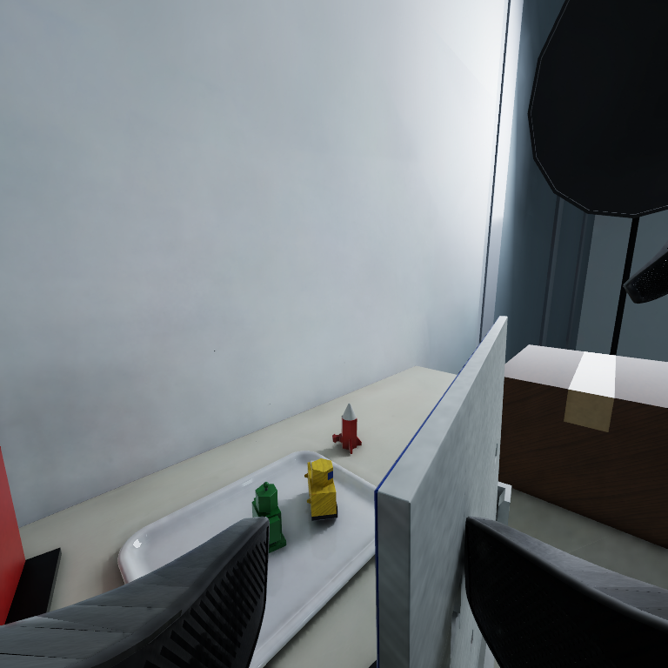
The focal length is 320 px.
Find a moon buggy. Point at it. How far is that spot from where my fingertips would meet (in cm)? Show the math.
Where the fingertips would meet: at (365, 555), depth ≈ 8.7 cm
Moon buggy: at (324, 504), depth ≈ 35.4 cm
Forward = object depth − fingertip depth = 35.4 − 8.7 = 26.7 cm
Right of the fingertips ≈ -1.9 cm
Down from the fingertips ≈ 13.0 cm
Total distance = √(forward² + right² + down²) = √(26.7² + (-1.9)² + 13.0²) = 29.8 cm
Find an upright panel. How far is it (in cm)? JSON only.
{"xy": [457, 483], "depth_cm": 6.9}
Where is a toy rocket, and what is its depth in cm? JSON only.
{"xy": [346, 439], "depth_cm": 51.2}
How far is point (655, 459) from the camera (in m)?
0.33
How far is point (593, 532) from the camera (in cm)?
35.0
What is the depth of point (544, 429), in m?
0.39
